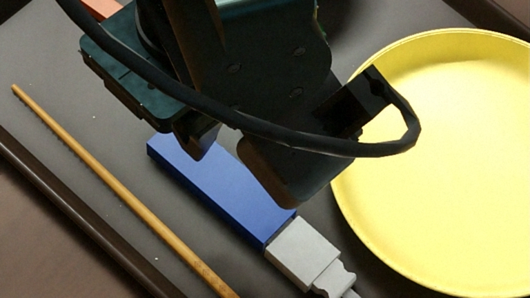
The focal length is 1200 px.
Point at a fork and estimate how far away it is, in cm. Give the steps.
Pixel: (303, 264)
Opposite edges: (298, 286), (334, 246)
Span in the image = sqrt((334 - 298)^2 + (286 - 246)^2) = 54 px
Physical span: about 3.2 cm
Depth = focal length * physical span / span in the image = 1200 * 3.2 / 54 = 71.1 cm
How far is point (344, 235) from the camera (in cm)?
72.6
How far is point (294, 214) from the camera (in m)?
0.717
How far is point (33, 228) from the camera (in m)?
0.719
